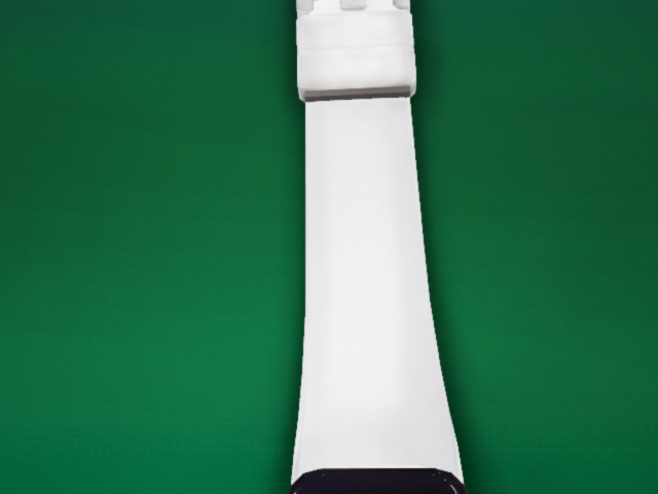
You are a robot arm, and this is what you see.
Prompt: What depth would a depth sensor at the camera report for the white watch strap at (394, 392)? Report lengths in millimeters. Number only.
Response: 118

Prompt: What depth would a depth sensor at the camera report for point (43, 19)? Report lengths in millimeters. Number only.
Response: 155

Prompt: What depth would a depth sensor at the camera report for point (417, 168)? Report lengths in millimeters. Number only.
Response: 140

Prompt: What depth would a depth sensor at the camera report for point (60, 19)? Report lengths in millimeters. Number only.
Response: 155

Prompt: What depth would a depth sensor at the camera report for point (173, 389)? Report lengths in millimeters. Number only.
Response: 126

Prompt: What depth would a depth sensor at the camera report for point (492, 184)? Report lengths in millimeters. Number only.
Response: 138

